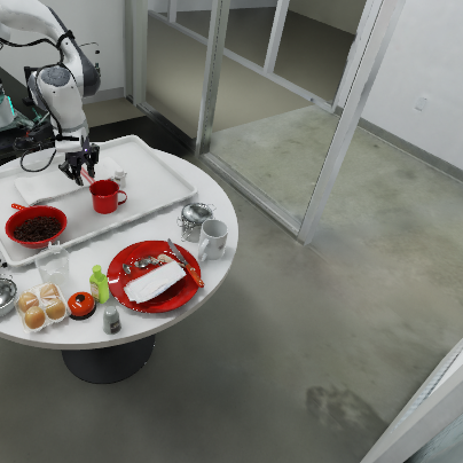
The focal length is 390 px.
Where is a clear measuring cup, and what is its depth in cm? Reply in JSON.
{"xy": [50, 269], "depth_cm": 105.4}
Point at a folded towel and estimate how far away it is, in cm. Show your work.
Location: (155, 285)
Edge pixels: (128, 296), (182, 268)
Span in pixels = √((182 − 128)² + (296 − 268)²) = 61 px
Actual span ≈ 16.1 cm
Depth = focal length × actual span / span in pixels = 390 × 16.1 / 61 = 102.9 cm
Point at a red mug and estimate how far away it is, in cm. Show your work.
Location: (106, 191)
Edge pixels: (91, 199), (125, 192)
Span in pixels = √((125 − 91)² + (199 − 192)²) = 35 px
Actual span ≈ 10.9 cm
Depth = focal length × actual span / span in pixels = 390 × 10.9 / 35 = 121.5 cm
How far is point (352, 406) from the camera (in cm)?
162.1
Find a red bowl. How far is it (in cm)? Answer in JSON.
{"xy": [60, 216], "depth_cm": 116.3}
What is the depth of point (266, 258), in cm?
222.3
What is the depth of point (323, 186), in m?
2.07
